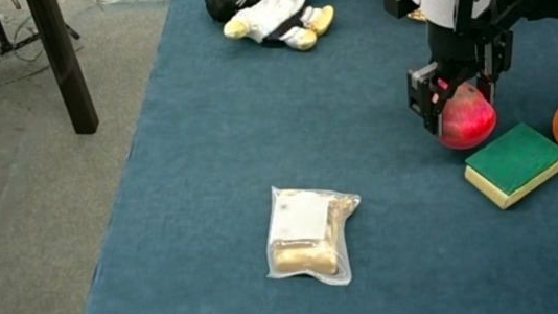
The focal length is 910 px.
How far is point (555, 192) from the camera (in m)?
1.045
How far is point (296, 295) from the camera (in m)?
0.992
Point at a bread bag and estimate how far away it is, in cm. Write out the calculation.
Location: (310, 241)
Edge pixels: (269, 230), (344, 238)
Span in the image = sqrt((344 - 269)^2 + (238 - 230)^2) = 75 px
Physical span ≈ 8.3 cm
Depth = focal length * physical span / span in the image = 910 * 8.3 / 75 = 100.7 cm
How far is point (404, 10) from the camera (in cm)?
102.1
